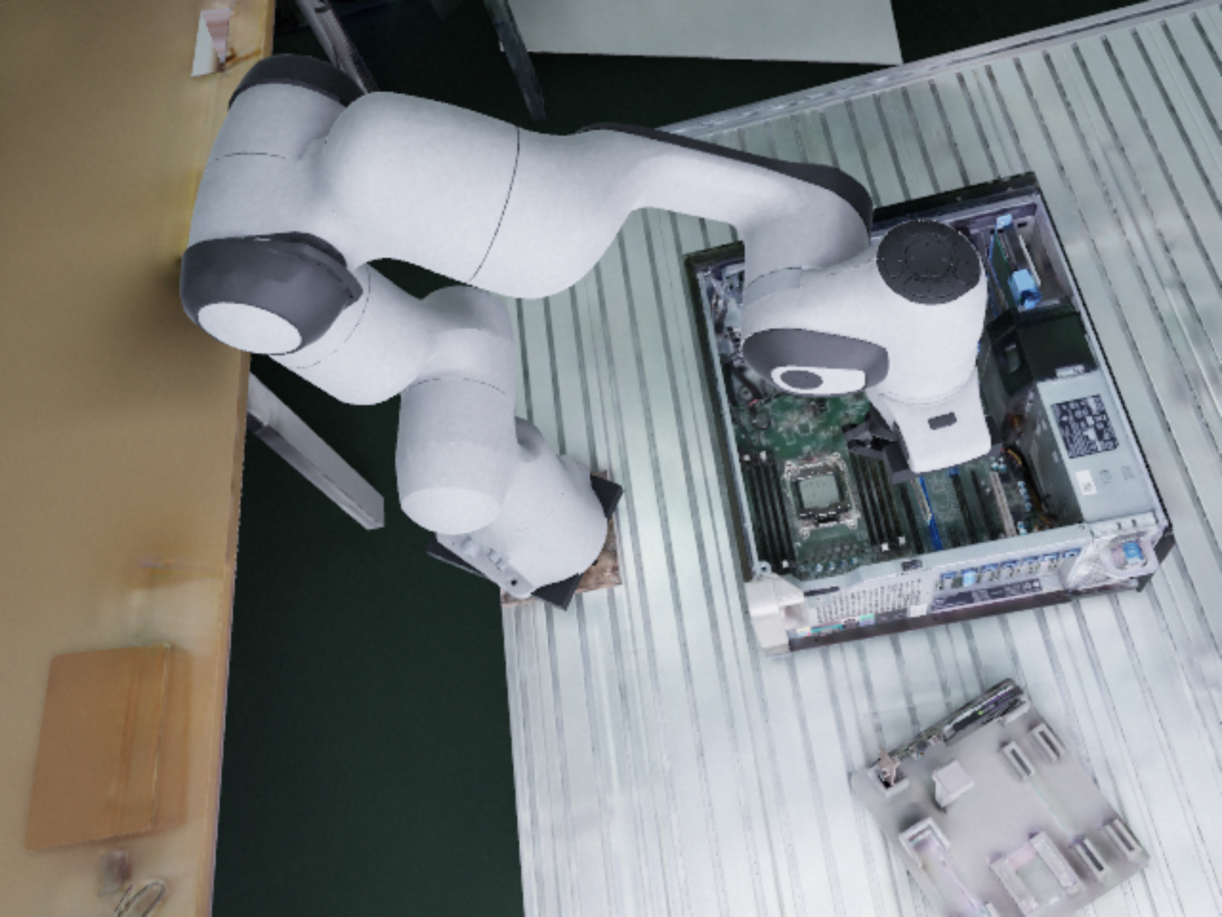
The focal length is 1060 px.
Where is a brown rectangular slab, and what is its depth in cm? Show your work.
Pixel: (88, 753)
Edges: (87, 840), (105, 649)
Span in pixels = sqrt((105 - 87)**2 + (840 - 649)**2) = 192 px
True span ~ 25.9 cm
Depth = focal length * true span / span in pixels = 1060 * 25.9 / 192 = 143.0 cm
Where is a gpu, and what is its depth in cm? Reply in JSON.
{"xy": [993, 703], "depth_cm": 107.0}
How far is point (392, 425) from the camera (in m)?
2.498
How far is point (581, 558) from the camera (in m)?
1.279
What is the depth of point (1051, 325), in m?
1.138
